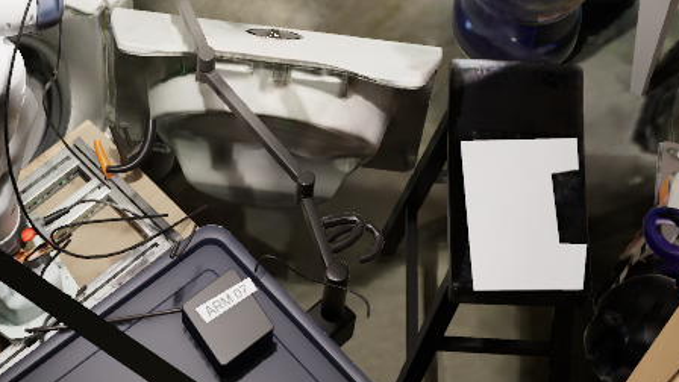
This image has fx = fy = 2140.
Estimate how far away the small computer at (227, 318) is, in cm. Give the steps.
Physical size ≈ 12.4 cm
Endpoints: (206, 286), (253, 356)
Apparent size = √((253 − 206)² + (356 − 286)²) = 84 px
Depth = focal length × physical size ÷ apparent size = 2140 × 12.4 ÷ 84 = 315.9 cm
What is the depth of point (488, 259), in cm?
355.1
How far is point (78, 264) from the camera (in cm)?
338.9
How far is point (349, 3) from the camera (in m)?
4.61
